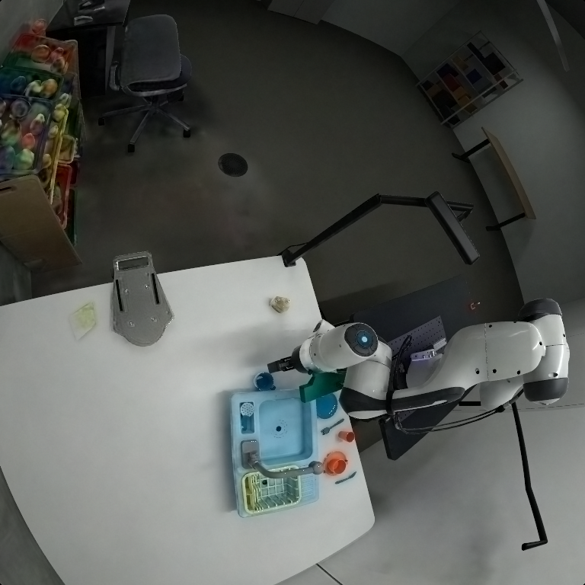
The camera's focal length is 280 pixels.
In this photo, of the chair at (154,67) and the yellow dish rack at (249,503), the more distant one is the chair.
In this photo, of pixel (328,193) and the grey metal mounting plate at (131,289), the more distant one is pixel (328,193).
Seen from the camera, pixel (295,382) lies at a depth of 917 mm.
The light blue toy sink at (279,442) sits 799 mm from the camera.
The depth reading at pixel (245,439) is 704 mm.
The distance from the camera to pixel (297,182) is 2002 mm.
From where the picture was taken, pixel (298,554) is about 737 mm away.
